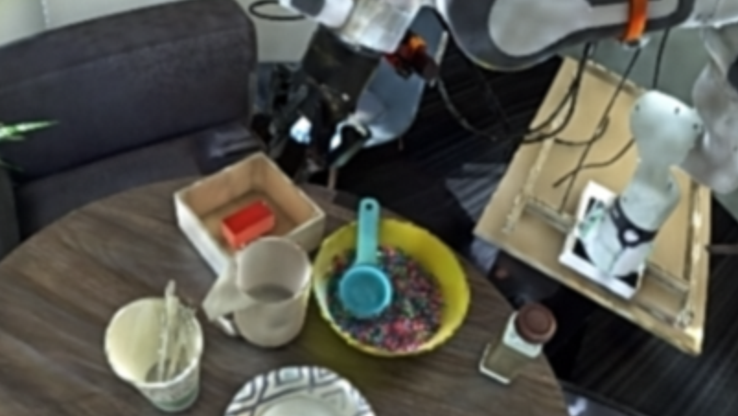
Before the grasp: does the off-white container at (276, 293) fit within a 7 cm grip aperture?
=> No.
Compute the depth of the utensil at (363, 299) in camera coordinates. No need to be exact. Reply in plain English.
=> About 58 cm.
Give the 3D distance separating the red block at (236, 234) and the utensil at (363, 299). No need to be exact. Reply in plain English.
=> Straight line: 17 cm.
